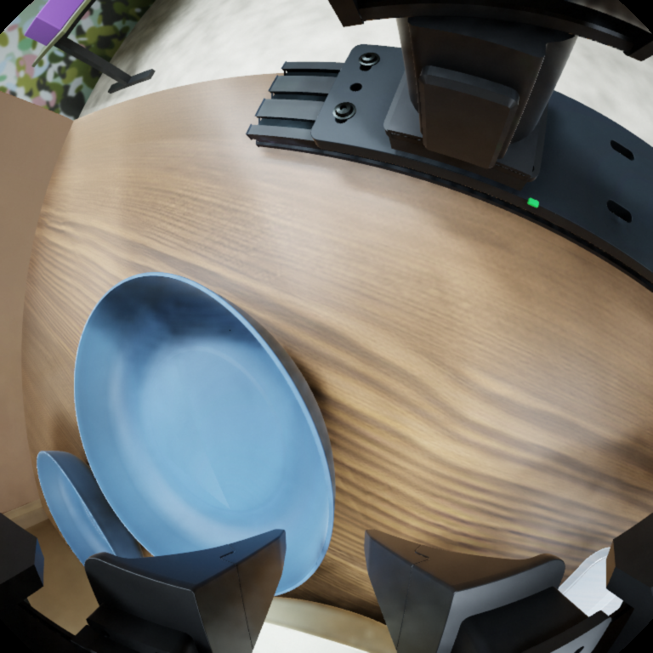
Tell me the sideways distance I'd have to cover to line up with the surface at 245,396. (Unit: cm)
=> 4.6 to the left
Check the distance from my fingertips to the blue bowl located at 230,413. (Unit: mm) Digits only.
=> 96
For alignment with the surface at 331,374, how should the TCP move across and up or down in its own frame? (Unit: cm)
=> 0.3 to the right and 6.6 up
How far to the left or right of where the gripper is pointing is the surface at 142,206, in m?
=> 0.148 to the left
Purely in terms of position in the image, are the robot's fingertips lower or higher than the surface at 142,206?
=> lower
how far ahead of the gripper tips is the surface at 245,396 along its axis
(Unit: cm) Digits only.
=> 6.0
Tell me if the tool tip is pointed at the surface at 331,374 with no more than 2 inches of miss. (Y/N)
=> N
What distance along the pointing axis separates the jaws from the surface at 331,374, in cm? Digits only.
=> 4.7
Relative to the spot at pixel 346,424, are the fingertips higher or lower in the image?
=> lower
